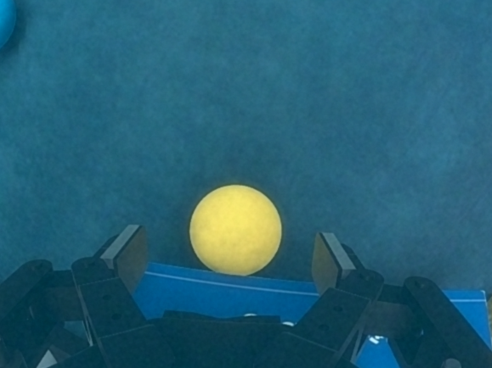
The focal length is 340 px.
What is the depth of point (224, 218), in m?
0.159
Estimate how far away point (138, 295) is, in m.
0.161
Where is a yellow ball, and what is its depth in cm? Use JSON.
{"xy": [251, 236], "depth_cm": 15.8}
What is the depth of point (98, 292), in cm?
8.0
